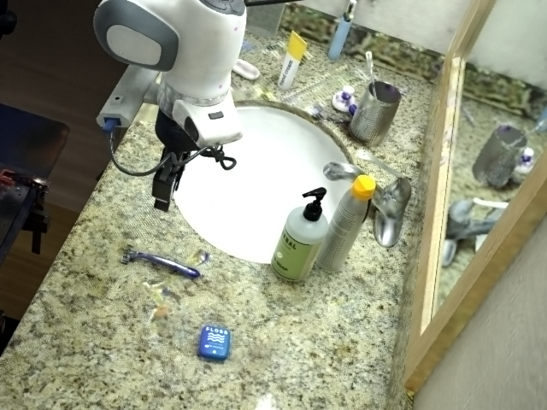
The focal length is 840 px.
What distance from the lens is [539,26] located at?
1.16 m

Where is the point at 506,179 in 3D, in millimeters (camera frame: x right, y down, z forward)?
(295, -32, 1063)

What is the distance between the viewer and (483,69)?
1.44 metres

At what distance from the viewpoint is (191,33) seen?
988 mm

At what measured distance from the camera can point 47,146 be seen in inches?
63.22

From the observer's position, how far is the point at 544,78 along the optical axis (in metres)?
1.05

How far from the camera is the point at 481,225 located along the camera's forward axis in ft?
3.63

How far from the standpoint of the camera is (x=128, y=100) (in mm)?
1072

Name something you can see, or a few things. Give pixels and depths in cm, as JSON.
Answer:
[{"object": "light blue cylinder", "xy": [344, 29], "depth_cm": 177.7}, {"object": "green soap bottle", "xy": [298, 253], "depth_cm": 132.3}, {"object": "faucet", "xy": [391, 213], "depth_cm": 150.1}, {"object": "long spray can", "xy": [349, 229], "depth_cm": 133.5}, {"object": "purple-blue razor", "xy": [173, 266], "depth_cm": 132.1}, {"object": "blue dental floss container", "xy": [213, 342], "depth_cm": 124.1}]

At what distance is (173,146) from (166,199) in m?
0.08

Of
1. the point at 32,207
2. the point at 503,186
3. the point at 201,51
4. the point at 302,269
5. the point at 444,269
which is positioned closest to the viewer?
the point at 201,51

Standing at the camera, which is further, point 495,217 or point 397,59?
point 397,59

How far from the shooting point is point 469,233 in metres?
1.15

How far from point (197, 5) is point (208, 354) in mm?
519

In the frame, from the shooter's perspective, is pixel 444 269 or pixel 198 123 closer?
pixel 198 123

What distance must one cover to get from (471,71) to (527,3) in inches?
10.53

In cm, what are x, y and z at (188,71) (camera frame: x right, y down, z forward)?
(-10.4, -16.3, 102.3)

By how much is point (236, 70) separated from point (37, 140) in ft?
1.37
